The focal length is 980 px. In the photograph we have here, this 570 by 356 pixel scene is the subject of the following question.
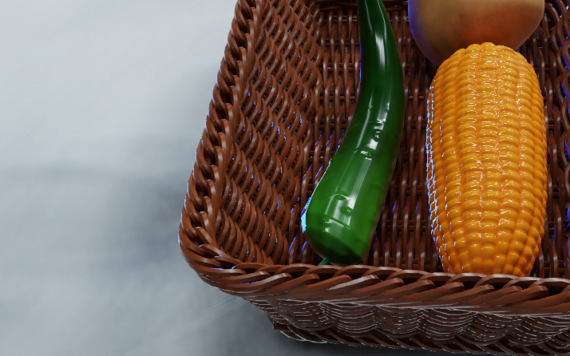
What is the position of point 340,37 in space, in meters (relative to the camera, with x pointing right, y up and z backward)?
(0.030, 0.078, -0.538)

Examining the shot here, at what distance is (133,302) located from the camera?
43.0cm

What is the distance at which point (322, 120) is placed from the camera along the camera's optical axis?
49.2 centimetres

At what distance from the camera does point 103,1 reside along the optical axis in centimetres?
60.7

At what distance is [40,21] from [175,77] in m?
0.11

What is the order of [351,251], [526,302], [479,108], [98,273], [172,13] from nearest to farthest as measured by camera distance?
[526,302]
[351,251]
[479,108]
[98,273]
[172,13]

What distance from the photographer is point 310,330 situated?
399 millimetres

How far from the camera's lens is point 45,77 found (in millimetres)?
555

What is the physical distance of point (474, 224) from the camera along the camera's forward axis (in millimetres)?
381

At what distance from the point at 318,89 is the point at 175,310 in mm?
147

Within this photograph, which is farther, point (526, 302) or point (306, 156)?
point (306, 156)

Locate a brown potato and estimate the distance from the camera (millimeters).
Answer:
[455,8], 465 millimeters

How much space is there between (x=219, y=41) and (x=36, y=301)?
202 millimetres

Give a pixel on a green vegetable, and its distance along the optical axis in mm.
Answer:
[379, 129], 443 mm

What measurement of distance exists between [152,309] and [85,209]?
0.247ft

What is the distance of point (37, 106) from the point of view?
53.6 centimetres

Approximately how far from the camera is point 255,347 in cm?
40.7

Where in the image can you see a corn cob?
(486, 183)

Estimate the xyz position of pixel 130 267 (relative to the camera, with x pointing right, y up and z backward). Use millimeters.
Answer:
(-71, -41, -445)

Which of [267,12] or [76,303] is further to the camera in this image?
[267,12]
